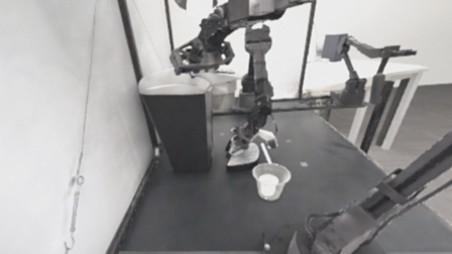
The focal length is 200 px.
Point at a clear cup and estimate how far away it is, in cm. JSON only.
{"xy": [278, 172], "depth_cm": 57.2}
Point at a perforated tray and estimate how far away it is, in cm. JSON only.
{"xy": [249, 149], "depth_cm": 73.6}
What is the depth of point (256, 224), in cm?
49.5
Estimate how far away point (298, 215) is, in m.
0.507
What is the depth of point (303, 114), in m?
1.053
